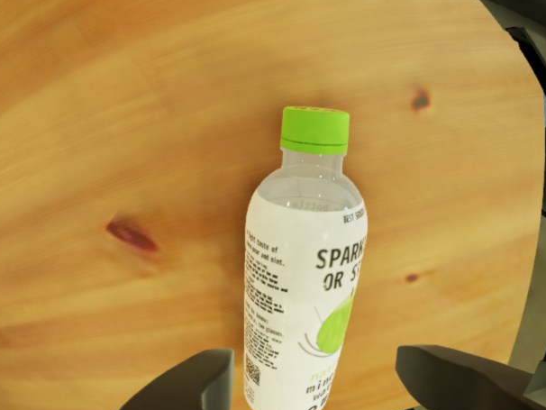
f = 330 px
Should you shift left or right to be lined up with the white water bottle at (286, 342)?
left
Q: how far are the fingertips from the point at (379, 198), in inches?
4.1
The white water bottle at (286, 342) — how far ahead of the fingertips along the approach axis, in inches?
0.6
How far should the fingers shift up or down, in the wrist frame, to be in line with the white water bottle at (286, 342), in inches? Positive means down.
-0.3
